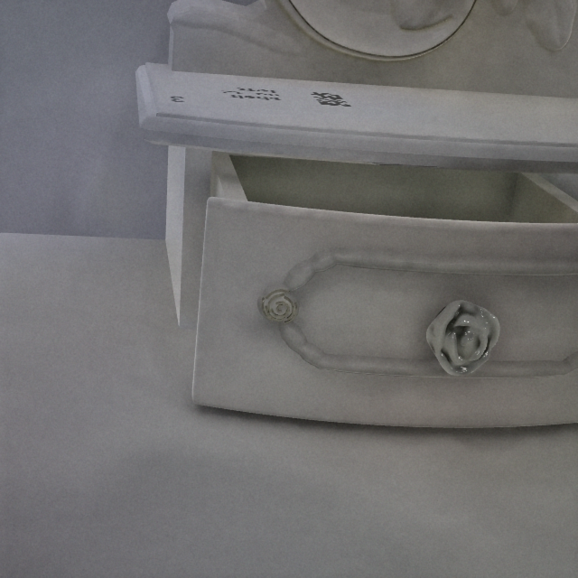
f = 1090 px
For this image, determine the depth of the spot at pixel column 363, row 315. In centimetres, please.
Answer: 37.2
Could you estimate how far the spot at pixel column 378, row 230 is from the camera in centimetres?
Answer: 36.1
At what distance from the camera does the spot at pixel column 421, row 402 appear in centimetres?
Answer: 38.5
